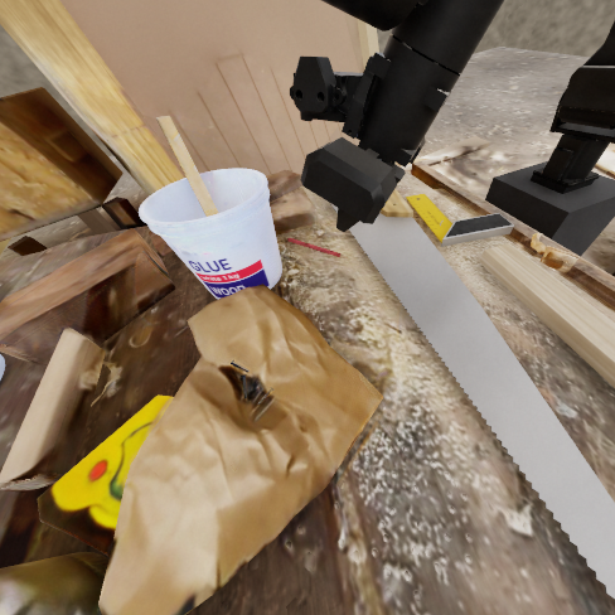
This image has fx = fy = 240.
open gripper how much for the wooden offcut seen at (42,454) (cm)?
4.3 cm
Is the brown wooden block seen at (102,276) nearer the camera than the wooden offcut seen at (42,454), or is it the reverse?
The wooden offcut
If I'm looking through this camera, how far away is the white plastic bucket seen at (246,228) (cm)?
22.9 cm
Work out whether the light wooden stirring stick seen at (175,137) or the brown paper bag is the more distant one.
The light wooden stirring stick
